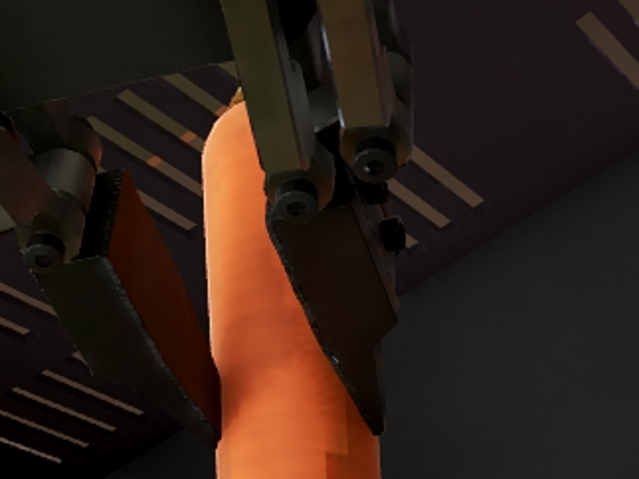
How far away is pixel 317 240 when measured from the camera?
0.758 ft

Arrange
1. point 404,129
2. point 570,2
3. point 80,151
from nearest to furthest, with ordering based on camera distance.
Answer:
point 404,129, point 80,151, point 570,2

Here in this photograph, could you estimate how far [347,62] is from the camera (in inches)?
7.79

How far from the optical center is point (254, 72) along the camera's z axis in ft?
0.66

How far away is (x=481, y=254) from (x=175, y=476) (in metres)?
0.15

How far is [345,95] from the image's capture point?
7.94 inches

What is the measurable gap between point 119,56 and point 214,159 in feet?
0.29

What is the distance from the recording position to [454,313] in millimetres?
565

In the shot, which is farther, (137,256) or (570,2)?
(570,2)

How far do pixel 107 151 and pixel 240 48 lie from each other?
0.894 ft

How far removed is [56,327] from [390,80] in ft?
1.10

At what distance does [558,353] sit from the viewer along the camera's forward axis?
53.7 cm

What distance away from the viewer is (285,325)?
27.3 cm

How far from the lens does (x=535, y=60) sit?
0.49 meters

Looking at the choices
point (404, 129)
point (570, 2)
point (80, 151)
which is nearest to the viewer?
point (404, 129)

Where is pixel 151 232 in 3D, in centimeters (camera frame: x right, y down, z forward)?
(-2.8, -0.1, 25.6)

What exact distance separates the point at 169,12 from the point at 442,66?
28.6cm

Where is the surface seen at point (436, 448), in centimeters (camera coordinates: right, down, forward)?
(4.0, 7.2, 55.0)

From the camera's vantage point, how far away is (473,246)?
0.57 m

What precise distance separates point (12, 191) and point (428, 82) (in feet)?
0.91

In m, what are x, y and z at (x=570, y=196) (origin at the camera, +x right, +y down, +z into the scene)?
(0.086, -0.015, 0.555)

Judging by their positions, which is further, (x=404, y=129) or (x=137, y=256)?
(x=137, y=256)
